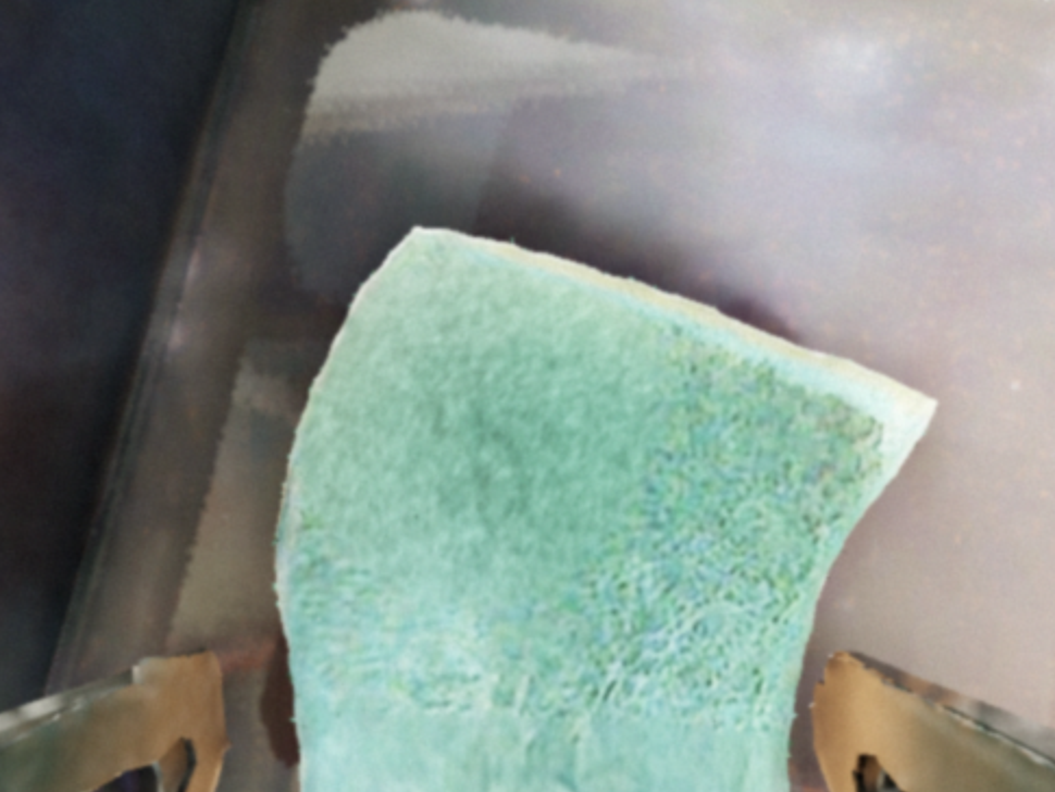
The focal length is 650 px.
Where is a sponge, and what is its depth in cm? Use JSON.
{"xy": [660, 475], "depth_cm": 7.3}
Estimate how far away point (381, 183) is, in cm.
10.7
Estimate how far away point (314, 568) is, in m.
0.075
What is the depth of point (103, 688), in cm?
6.5
